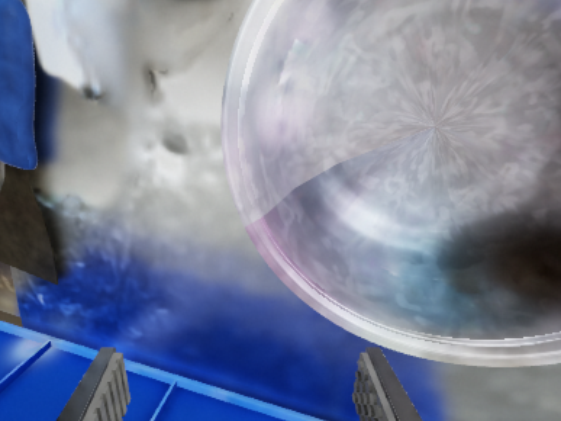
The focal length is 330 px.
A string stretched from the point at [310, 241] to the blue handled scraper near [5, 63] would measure 201 mm.
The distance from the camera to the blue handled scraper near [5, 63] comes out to 171 mm.
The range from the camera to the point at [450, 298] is 166 mm.
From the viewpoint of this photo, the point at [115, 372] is 103 mm away.
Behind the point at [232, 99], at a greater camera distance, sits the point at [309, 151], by 44 mm.
